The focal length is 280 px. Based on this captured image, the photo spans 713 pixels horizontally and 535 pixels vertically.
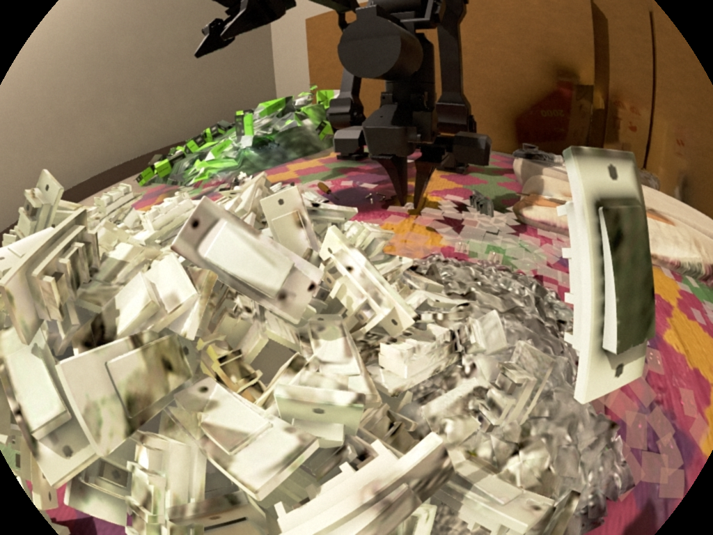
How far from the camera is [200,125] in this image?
148.2cm

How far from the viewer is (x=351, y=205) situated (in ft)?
1.294

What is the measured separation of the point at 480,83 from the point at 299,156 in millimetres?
647

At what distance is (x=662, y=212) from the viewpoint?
10.08 inches

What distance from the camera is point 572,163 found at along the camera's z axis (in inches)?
1.60

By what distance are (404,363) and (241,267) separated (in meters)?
0.074

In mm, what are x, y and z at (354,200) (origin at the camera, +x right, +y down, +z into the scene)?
(-4, -102, 411)

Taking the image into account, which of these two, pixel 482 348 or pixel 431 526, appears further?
pixel 482 348

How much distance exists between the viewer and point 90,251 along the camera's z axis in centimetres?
6.8

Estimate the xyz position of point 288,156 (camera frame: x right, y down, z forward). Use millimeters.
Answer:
(-192, -314, 722)

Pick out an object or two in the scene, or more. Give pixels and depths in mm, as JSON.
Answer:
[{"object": "off-white plastic fitting", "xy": [377, 487], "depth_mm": 46}]

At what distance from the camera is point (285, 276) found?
95mm

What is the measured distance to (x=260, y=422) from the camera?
0.206 feet

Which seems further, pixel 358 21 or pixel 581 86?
pixel 581 86

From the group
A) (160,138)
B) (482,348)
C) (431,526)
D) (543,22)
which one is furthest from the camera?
(160,138)

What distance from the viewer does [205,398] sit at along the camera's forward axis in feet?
0.221

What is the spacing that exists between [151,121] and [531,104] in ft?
6.305

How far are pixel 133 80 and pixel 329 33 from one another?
1193mm
